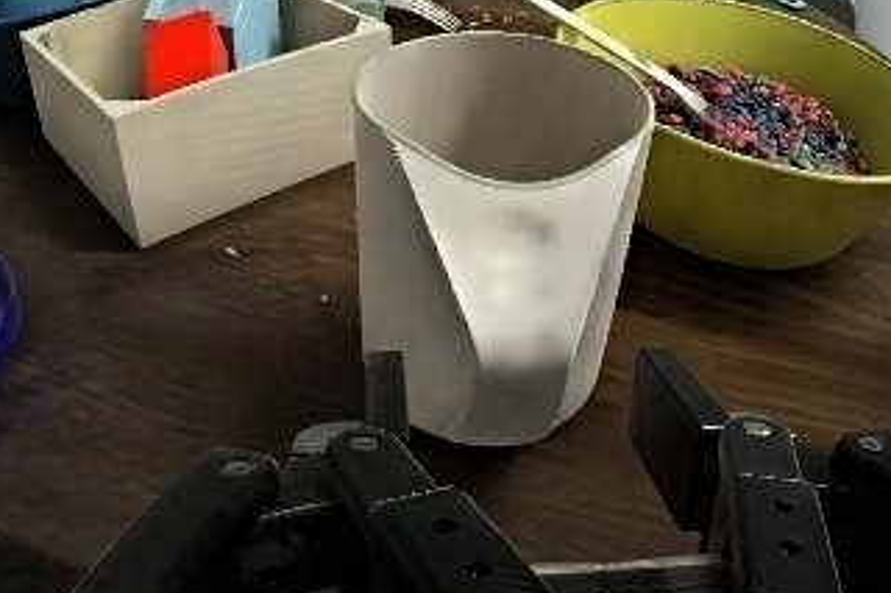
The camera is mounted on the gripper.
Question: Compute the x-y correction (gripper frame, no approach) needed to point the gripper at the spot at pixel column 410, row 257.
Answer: left by 0.020 metres, up by 0.014 metres

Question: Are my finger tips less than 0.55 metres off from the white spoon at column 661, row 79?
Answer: yep

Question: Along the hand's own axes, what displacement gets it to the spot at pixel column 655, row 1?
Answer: right by 0.110 metres, up by 0.091 metres, forward by 0.255 metres

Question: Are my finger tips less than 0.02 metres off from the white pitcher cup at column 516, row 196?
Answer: nope

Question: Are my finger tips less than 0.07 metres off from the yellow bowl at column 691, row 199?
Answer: nope

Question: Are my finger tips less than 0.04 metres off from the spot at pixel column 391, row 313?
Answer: nope

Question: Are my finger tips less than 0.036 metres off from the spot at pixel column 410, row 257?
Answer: nope

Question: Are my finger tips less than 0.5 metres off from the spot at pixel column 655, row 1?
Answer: yep

